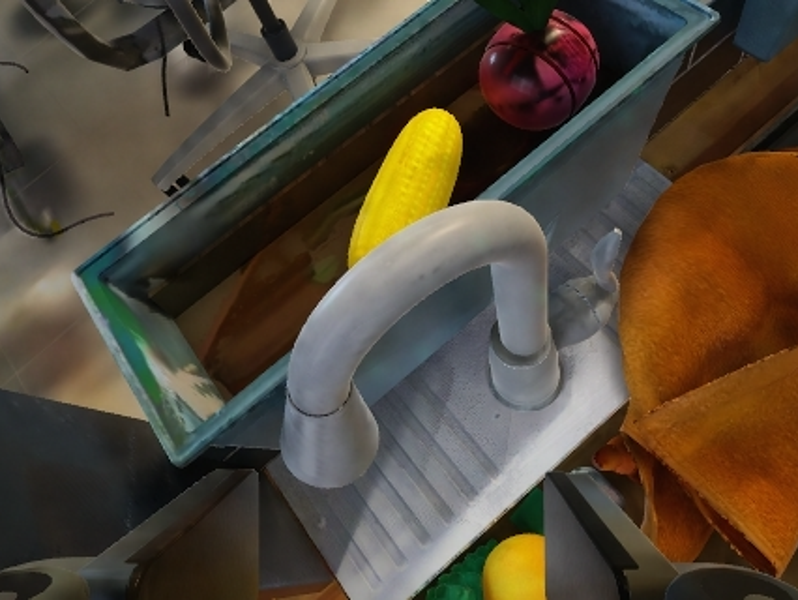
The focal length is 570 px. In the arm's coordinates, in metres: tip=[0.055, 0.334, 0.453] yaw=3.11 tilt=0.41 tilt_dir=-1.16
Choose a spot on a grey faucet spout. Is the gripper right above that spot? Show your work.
Grey faucet spout: at (368, 304)
Spot straight below the gripper: (511, 530)
Gap right in the image ≈ -0.018 m
Gap up in the image ≈ 0.055 m
Image right, in the arm's axes = (cos(yaw), sin(yaw)) = (cos(3.11), sin(3.11)) = (-1.000, 0.032)
Image up, in the arm's axes = (-sin(yaw), cos(yaw)) = (-0.032, -1.000)
Move = gap right × image right + gap up × image up = -0.018 × (-1.000, 0.032) + 0.055 × (-0.032, -1.000) = (0.016, -0.056) m
New position = tip + move = (0.055, 0.334) + (0.016, -0.056) = (0.071, 0.278) m
Length of the move = √(0.016² + (-0.056)²) = 0.058 m
Lined up (within 0.02 m)? 0.058 ≥ 0.02, so no
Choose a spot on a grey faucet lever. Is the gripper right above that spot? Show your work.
Grey faucet lever: at (576, 315)
Spot straight below the gripper: (511, 530)
Gap right in the image ≈ 0.047 m
Gap up in the image ≈ 0.105 m
Image right, in the arm's axes = (cos(yaw), sin(yaw)) = (cos(3.11), sin(3.11)) = (-1.000, 0.032)
Image up, in the arm's axes = (-sin(yaw), cos(yaw)) = (-0.032, -1.000)
Move = gap right × image right + gap up × image up = 0.047 × (-1.000, 0.032) + 0.105 × (-0.032, -1.000) = (-0.050, -0.103) m
New position = tip + move = (0.055, 0.334) + (-0.050, -0.103) = (0.005, 0.231) m
Length of the move = √((-0.050)² + (-0.103)²) = 0.114 m
Lined up (within 0.02 m)? 0.114 ≥ 0.02, so no
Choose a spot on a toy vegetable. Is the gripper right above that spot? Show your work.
Toy vegetable: at (517, 70)
Spot straight below the gripper: (511, 530)
Gap right in the image ≈ 0.025 m
Gap up in the image ≈ 0.176 m
Image right, in the arm's axes = (cos(yaw), sin(yaw)) = (cos(3.11), sin(3.11)) = (-1.000, 0.032)
Image up, in the arm's axes = (-sin(yaw), cos(yaw)) = (-0.032, -1.000)
Move = gap right × image right + gap up × image up = 0.025 × (-1.000, 0.032) + 0.176 × (-0.032, -1.000) = (-0.031, -0.175) m
New position = tip + move = (0.055, 0.334) + (-0.031, -0.175) = (0.024, 0.159) m
Length of the move = √((-0.031)² + (-0.175)²) = 0.178 m
Lined up (within 0.02 m)? 0.178 ≥ 0.02, so no
